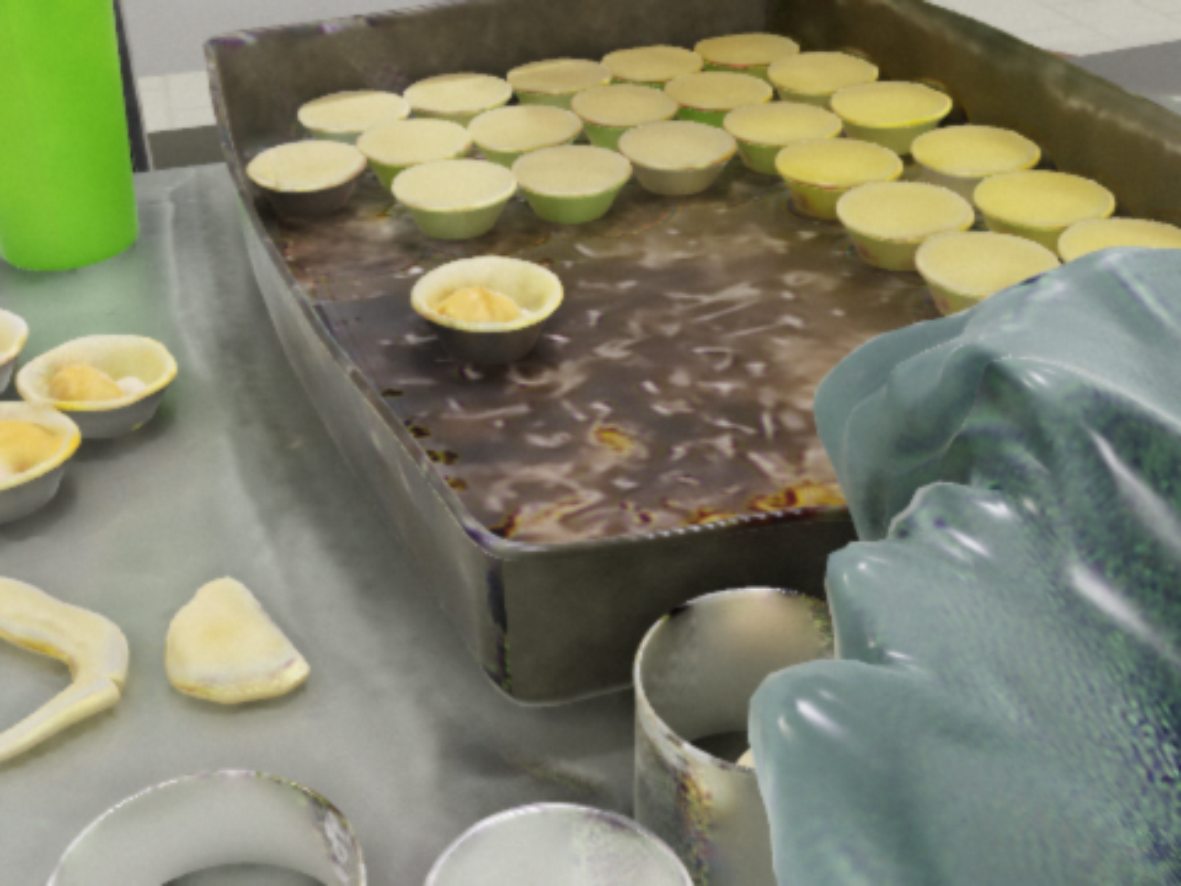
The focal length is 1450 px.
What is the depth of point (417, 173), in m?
0.615
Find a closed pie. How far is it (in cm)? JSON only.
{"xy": [564, 193], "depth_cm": 59.4}
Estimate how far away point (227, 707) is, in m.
0.380
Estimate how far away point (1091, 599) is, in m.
0.234
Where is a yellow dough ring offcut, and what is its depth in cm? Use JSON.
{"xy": [62, 638], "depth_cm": 39.3}
